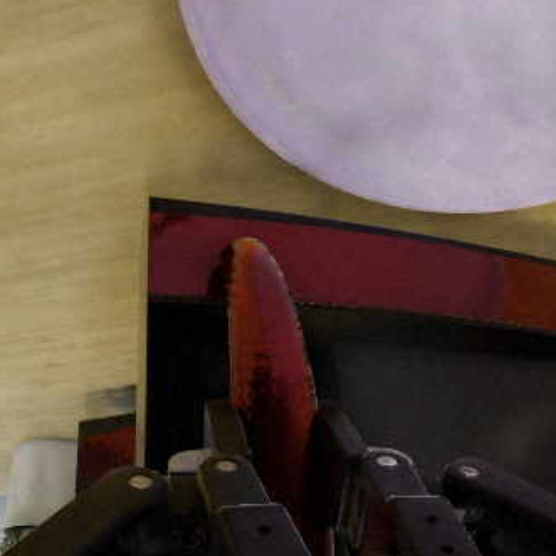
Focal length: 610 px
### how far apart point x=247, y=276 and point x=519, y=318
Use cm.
14.3 cm

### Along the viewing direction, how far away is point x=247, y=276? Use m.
0.185 m

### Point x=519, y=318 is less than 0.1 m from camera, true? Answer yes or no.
no

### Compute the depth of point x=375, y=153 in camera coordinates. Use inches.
10.8 in

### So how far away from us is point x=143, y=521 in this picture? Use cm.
10.5 cm

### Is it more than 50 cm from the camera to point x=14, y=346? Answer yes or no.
no

